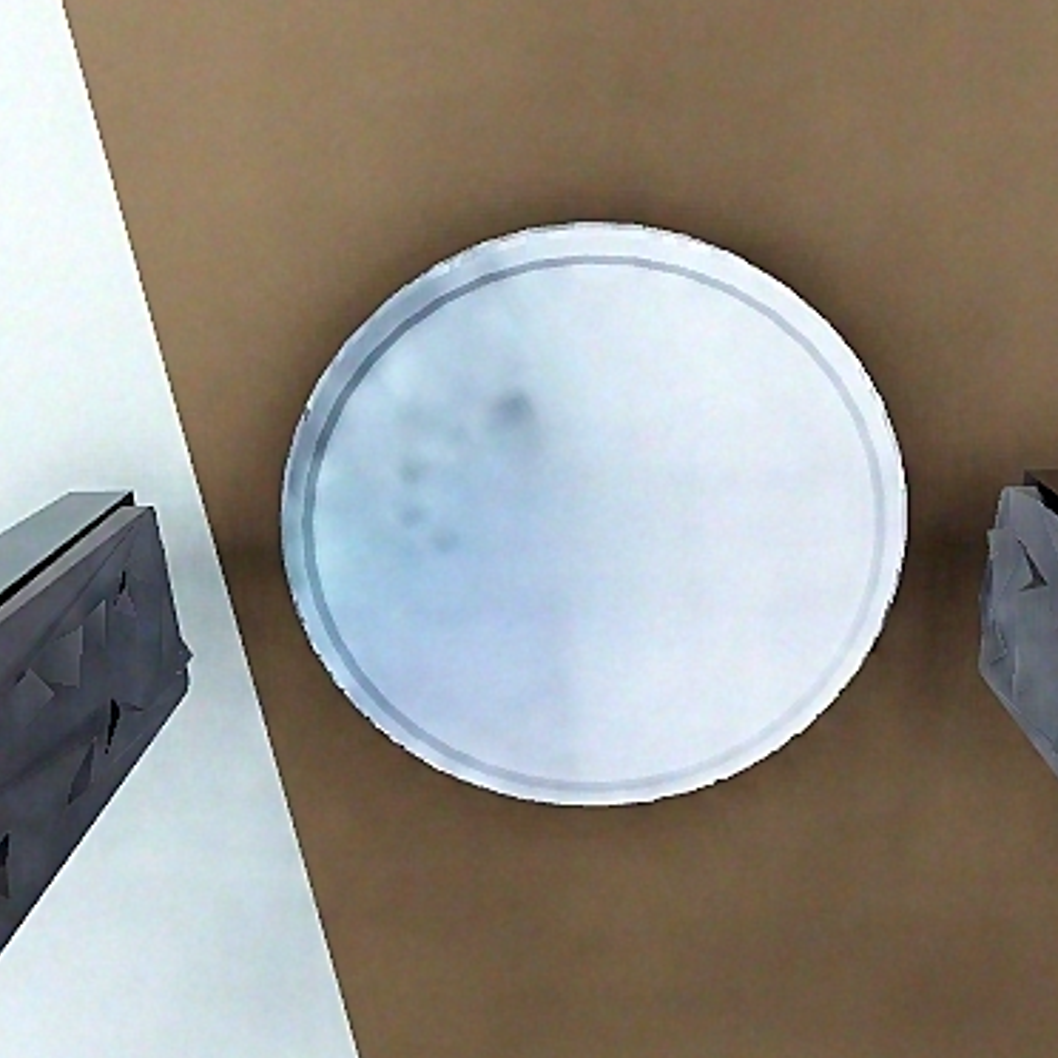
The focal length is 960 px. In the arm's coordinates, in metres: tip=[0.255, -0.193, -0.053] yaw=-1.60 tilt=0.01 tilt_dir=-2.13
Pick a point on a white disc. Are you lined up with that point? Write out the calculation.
White disc: pixel (459, 504)
Spot straight below the gripper: (581, 547)
Gap right in the picture ≈ -0.010 m
Gap up in the picture ≈ 0.004 m
Picture right, in the arm's axes = (cos(yaw), sin(yaw)) = (cos(-1.60), sin(-1.60)) = (-0.029, -1.000)
Picture up, in the arm's axes = (-sin(yaw), cos(yaw)) = (1.000, -0.029)
Move = gap right · picture right + gap up · picture up = -0.010 · (-0.029, -1.000) + 0.004 · (1.000, -0.029) = (0.004, 0.010) m
Target = tip + move = (0.255, -0.193) + (0.004, 0.010) = (0.259, -0.183) m
Distance to move = √(0.004² + 0.010²) = 0.011 m
Lined up (within 0.02 m)? 0.011 < 0.02, so yes
